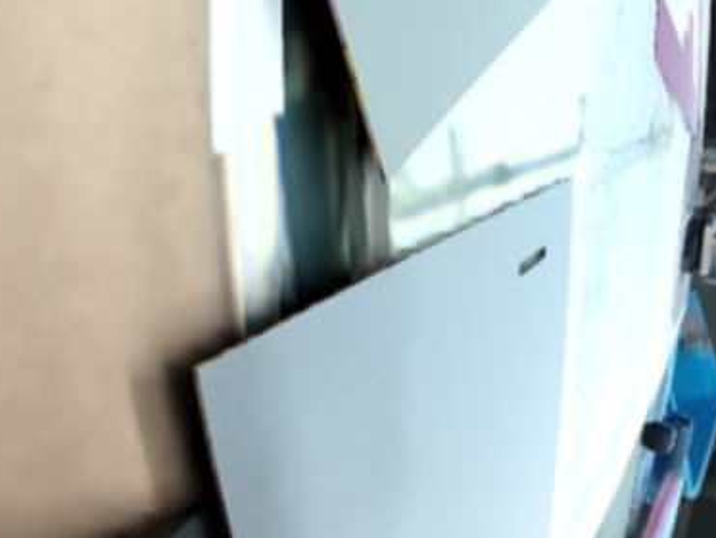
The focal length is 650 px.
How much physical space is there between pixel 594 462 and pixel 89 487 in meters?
0.414

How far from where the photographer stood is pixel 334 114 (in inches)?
5.59

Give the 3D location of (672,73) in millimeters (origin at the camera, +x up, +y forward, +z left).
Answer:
(184, 525, -280)

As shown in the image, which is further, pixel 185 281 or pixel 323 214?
pixel 323 214

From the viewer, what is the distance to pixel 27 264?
80 millimetres

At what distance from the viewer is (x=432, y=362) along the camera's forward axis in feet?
0.537

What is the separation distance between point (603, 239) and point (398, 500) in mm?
241

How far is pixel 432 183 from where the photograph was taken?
0.160 metres

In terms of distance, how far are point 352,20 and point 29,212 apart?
0.068 m

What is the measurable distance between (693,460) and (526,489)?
1569mm

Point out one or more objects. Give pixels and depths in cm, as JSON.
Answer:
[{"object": "light grey plate", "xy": [415, 360], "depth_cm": 15.5}]

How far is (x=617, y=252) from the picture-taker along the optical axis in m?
0.385

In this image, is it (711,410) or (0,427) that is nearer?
(0,427)

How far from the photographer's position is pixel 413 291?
0.150 metres

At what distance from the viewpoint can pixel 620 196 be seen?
1.235ft

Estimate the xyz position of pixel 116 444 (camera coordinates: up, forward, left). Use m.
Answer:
(-0.027, 0.096, 0.039)

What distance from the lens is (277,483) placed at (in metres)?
0.113

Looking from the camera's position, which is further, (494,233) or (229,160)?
(494,233)
